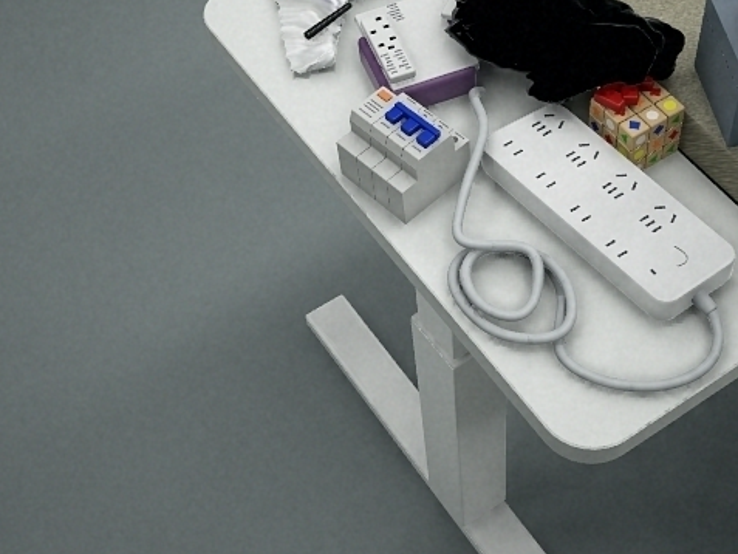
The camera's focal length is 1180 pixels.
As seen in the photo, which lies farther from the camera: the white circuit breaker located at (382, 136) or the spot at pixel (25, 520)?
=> The spot at pixel (25, 520)
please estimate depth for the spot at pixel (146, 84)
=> Approximately 2094 mm
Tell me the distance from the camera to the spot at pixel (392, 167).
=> Approximately 940 mm
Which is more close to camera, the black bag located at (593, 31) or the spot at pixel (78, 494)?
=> The black bag located at (593, 31)
